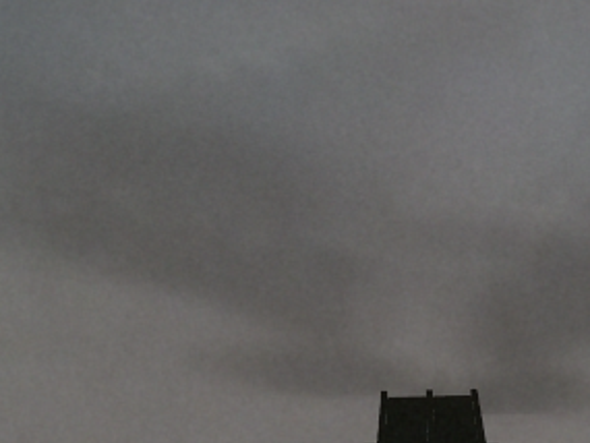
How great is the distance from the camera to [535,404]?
0.208 metres

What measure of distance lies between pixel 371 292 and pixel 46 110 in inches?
4.70

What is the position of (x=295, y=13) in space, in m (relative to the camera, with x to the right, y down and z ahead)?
(0.001, -0.061, 0.157)

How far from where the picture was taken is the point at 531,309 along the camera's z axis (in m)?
0.188

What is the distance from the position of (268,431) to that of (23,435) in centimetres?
9.6

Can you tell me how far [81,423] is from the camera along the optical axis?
0.251 meters

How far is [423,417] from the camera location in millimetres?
146

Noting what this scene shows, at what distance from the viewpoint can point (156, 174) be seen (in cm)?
19.1

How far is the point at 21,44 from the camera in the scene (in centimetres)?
17.9

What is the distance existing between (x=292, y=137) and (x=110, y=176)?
61 millimetres

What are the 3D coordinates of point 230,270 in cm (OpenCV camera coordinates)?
(-1.9, 1.6, 20.4)

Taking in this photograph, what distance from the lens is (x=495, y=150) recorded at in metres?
0.163

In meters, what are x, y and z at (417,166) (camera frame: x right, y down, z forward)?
(0.040, -0.018, 0.171)

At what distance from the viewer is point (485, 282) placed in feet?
0.612

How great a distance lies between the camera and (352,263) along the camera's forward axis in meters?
0.193
